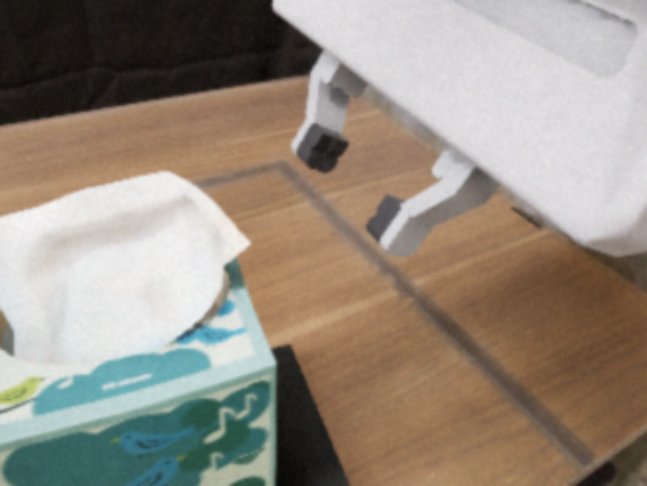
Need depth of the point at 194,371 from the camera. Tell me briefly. I'd say 21.2 centimetres.
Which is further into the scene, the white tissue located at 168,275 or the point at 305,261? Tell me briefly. The point at 305,261, I'd say.
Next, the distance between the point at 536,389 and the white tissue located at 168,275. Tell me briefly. That's roughly 37.4 centimetres.
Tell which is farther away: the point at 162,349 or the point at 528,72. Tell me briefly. The point at 162,349 is deeper.
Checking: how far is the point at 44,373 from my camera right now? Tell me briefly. I'd say 20.6 centimetres.
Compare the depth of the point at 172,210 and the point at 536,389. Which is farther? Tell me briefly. Looks like the point at 536,389.
